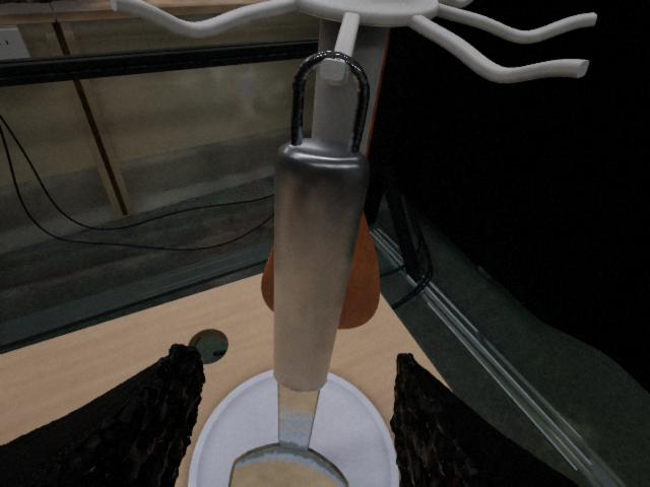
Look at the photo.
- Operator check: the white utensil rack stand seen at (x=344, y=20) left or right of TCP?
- right
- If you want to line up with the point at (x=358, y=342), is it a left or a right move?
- right
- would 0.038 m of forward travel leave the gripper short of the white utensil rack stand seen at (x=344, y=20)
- nope
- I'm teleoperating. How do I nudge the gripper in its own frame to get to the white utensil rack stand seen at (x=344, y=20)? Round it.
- right 0.01 m; up 0.08 m; forward 0.02 m
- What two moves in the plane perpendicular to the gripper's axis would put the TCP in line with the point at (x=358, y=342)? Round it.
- right 0.05 m; down 0.25 m
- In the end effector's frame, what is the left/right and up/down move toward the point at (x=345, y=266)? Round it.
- right 0.01 m; up 0.02 m
